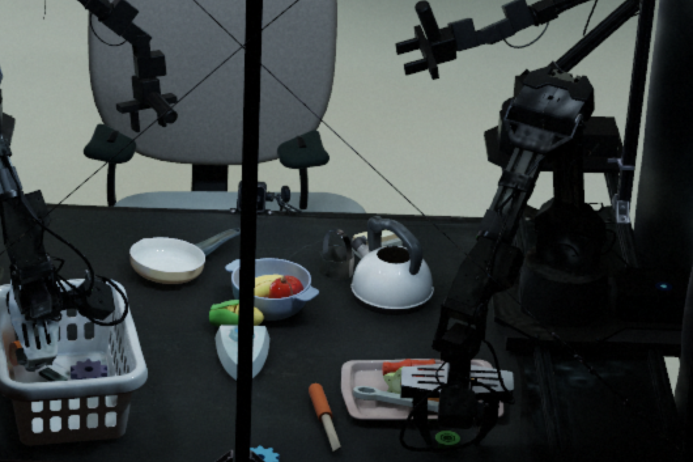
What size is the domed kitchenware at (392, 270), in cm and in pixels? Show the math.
True size ≈ 14.2 cm
Edges: (392, 220), (392, 315)
Size in pixels = 315 - 220 = 95 px
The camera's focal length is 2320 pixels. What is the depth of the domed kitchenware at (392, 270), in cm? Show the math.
Distance from the camera = focal length * true size / size in pixels = 2320 * 14.2 / 95 = 346.8 cm
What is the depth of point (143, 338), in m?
3.406
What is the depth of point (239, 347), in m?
2.982
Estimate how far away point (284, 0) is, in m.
4.238
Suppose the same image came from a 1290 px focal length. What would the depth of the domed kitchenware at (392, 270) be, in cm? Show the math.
Distance from the camera = focal length * true size / size in pixels = 1290 * 14.2 / 95 = 192.8 cm
